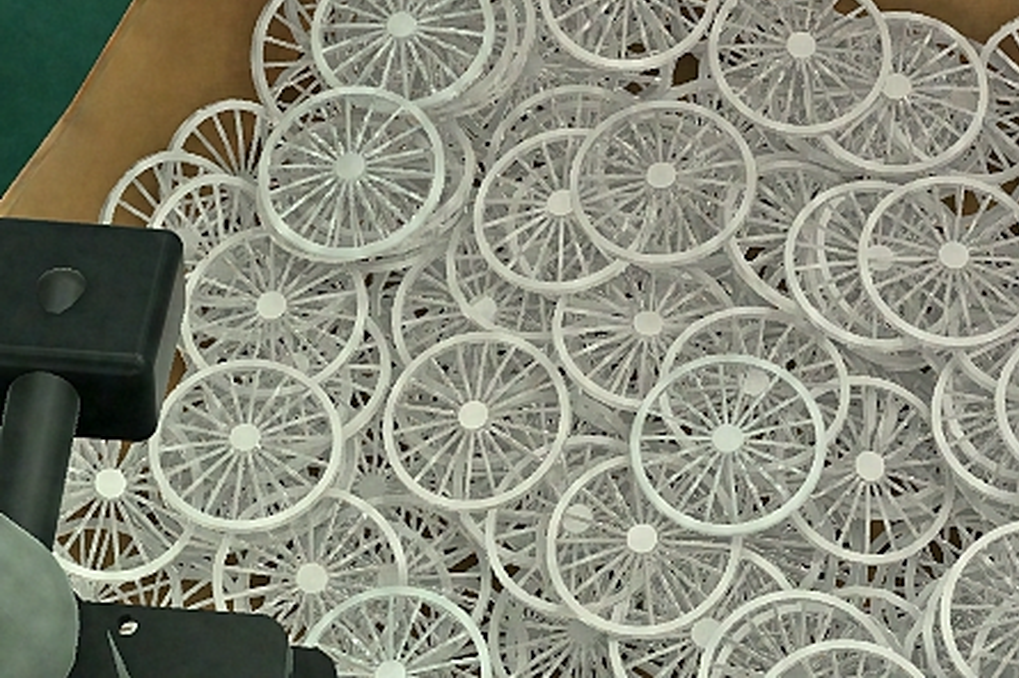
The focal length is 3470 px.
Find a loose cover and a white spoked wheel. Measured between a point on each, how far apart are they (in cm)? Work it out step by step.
Loose cover: pixel (356, 166), depth ~ 95.2 cm
White spoked wheel: pixel (587, 182), depth ~ 95.8 cm
Gap across the image ~ 6.3 cm
Depth gap = 95.8 - 95.2 = 0.6 cm
Total distance = sqrt(gap across the image**2 + depth gap**2) = sqrt(6.3**2 + 0.6**2) = 6.3 cm
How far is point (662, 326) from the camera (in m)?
0.941
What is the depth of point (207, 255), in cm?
96.1
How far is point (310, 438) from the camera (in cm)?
93.1
